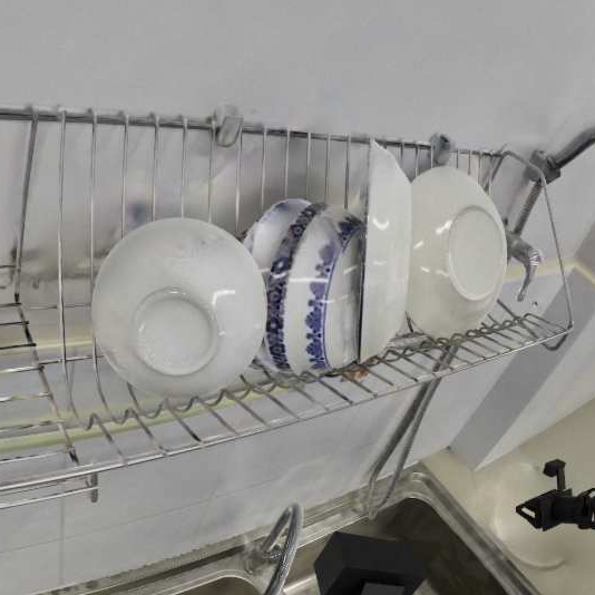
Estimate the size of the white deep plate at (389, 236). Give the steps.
Actual size ≈ 16.7 cm
Edges: (380, 351), (391, 153)
Size in pixels = √((391 − 380)² + (351 − 153)²) = 198 px
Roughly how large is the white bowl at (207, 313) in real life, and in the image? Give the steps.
Actual size ≈ 13.2 cm
Edges: (179, 217), (179, 398)
Size in pixels = 398 − 217 = 181 px
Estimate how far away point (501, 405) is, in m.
1.327
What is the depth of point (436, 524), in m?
1.247
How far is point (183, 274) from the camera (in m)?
0.375
